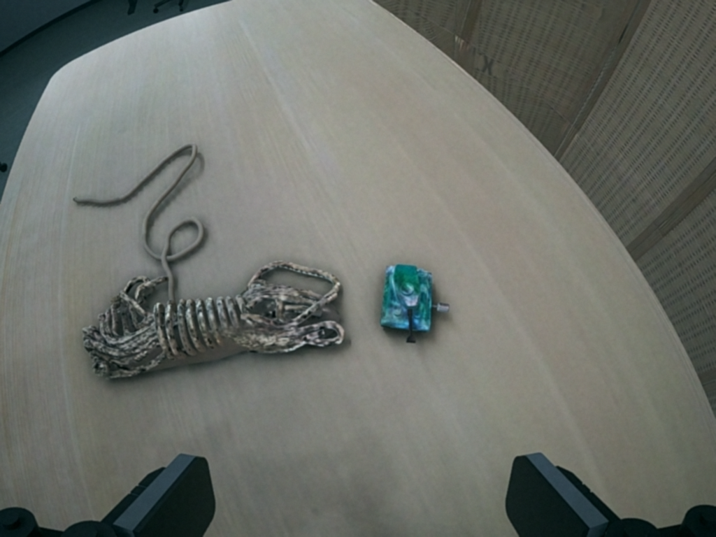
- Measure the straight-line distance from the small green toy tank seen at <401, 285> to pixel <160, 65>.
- about 0.522 m
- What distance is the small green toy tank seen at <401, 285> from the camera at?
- about 0.239 m
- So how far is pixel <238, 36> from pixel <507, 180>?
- about 0.482 m
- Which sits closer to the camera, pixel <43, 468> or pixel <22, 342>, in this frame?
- pixel <43, 468>
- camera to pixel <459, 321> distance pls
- about 0.260 m
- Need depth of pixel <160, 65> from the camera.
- about 0.439 m
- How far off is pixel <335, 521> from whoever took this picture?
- about 0.188 m
